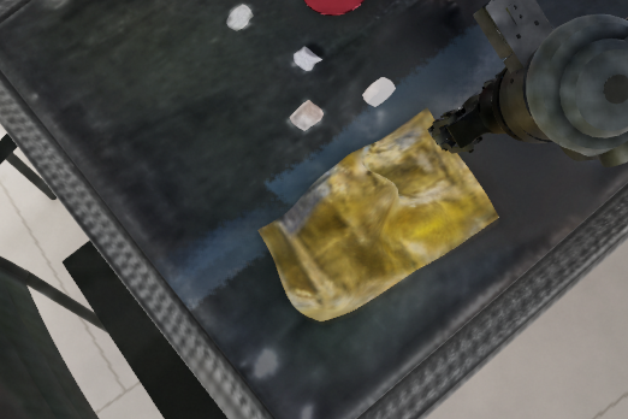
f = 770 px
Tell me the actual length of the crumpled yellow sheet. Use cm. 24.5 centimeters.
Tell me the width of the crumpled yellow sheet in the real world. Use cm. 15.4 centimeters.
